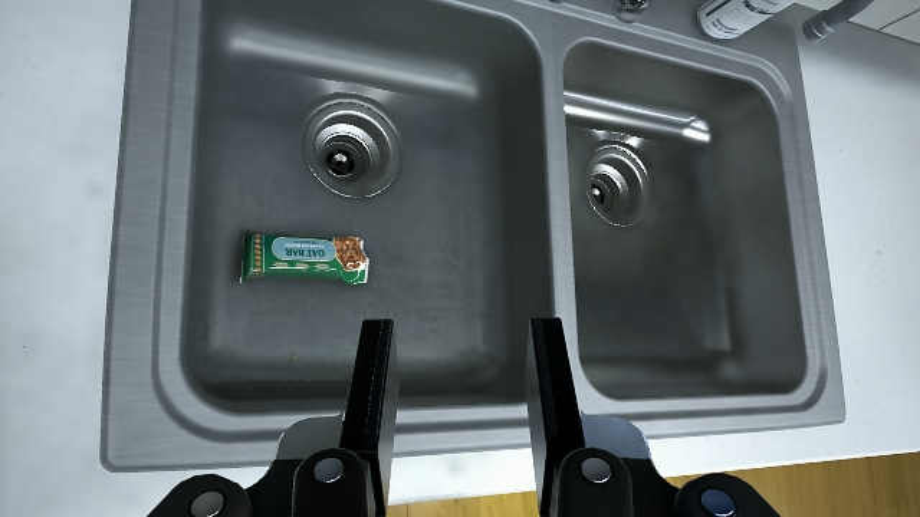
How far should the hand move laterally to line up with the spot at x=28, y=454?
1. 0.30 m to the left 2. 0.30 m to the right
1. 0.30 m to the left
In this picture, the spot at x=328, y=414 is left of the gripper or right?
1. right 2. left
2. left
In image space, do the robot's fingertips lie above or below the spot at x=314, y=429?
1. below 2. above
2. above
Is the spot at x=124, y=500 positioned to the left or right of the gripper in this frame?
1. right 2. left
2. left
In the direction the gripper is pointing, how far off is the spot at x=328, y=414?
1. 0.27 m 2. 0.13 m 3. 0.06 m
1. 0.27 m
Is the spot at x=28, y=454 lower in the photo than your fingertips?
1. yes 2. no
1. yes
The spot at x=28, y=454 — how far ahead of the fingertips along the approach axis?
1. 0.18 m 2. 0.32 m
1. 0.18 m
